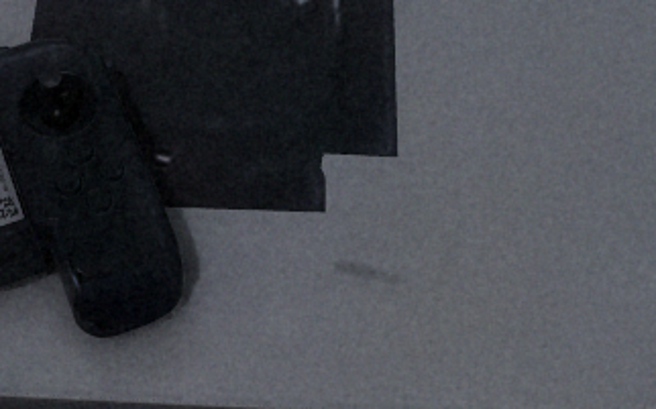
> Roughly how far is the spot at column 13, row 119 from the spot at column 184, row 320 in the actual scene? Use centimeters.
About 9.7 cm.
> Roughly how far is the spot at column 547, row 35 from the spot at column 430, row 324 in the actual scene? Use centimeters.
About 14.2 cm.
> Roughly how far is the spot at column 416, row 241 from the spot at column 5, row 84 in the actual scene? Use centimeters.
About 16.5 cm.
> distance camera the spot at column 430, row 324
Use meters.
About 0.415 m.
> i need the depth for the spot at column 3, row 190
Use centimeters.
About 41.6 cm.
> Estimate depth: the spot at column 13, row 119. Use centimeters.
About 41.5 cm.
